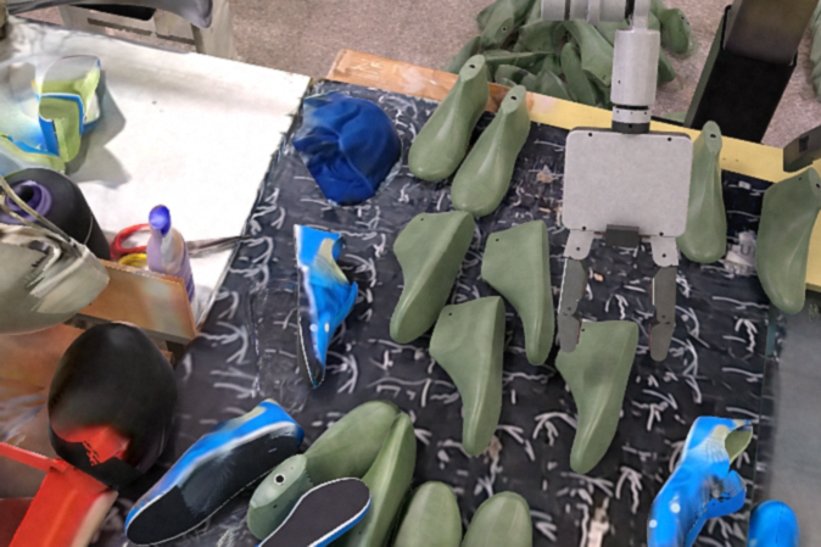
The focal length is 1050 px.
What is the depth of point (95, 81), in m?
1.713
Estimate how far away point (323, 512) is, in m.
1.251
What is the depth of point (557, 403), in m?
1.468
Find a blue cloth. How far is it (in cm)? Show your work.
Position in the image: (353, 140)
Edge pixels: (307, 167), (389, 117)
Size in pixels = sqrt((389 - 307)**2 + (167 - 117)**2) = 96 px
True size ~ 16.2 cm
Depth = focal length * true size / size in pixels = 1050 * 16.2 / 96 = 177.2 cm
